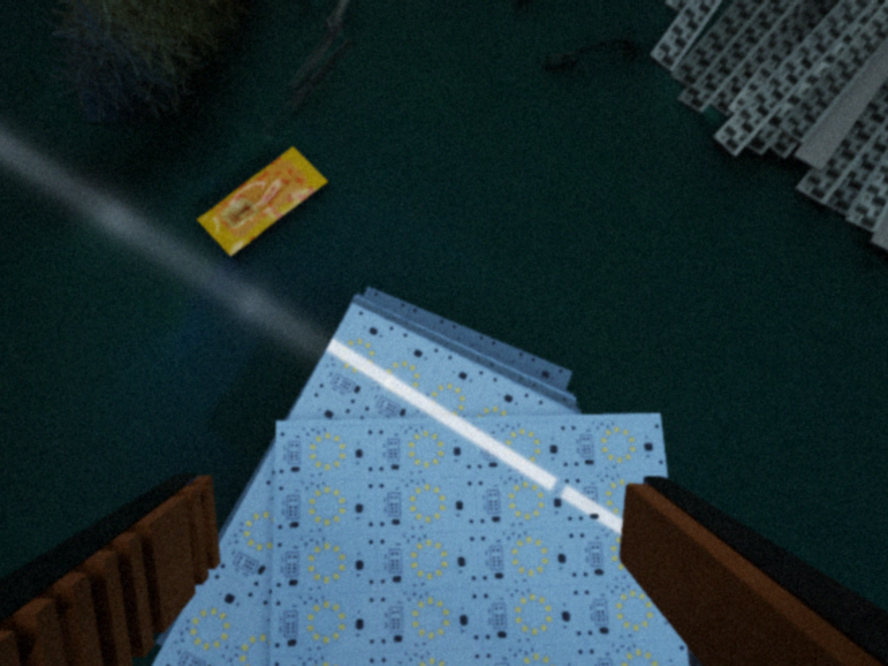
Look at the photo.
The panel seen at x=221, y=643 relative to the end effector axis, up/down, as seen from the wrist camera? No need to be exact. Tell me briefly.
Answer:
Just 15 centimeters down.
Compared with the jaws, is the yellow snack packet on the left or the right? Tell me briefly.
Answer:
Left!
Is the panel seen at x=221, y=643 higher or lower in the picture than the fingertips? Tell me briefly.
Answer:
In the picture, the panel seen at x=221, y=643 appears lower than the fingertips.
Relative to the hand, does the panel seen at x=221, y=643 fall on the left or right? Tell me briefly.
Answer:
I'm going with left.
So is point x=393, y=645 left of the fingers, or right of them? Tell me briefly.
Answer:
For point x=393, y=645, it's left.
